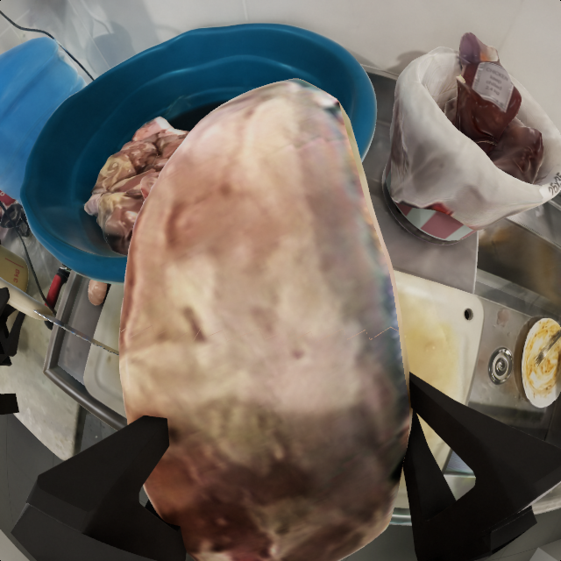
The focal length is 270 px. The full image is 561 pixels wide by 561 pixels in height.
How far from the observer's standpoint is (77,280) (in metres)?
0.34

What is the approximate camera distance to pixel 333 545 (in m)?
0.06

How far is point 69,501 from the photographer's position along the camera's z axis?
2.9 centimetres

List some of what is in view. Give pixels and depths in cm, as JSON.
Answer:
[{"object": "dirty white plate", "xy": [536, 387], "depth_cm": 46.0}, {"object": "raw meat", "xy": [230, 458], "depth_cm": 6.9}, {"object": "knife", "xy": [26, 301], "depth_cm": 20.1}]

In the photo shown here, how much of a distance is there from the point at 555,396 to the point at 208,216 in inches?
36.29

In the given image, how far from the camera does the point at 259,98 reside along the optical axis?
8.5 centimetres

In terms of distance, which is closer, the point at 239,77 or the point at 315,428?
the point at 315,428

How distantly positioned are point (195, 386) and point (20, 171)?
19.43 inches

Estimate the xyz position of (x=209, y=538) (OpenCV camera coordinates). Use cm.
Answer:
(-2.4, 9.0, 6.2)

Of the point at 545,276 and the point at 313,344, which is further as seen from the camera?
the point at 545,276

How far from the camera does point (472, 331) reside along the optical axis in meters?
0.28

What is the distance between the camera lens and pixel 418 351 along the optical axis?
279 millimetres

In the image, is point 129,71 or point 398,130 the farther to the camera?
point 129,71

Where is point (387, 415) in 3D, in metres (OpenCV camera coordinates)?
(0.034, 0.043, 0.075)

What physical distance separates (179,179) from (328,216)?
48mm

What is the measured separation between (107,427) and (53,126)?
144.3cm

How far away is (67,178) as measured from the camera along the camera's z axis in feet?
0.85

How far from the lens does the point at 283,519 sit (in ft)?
0.22
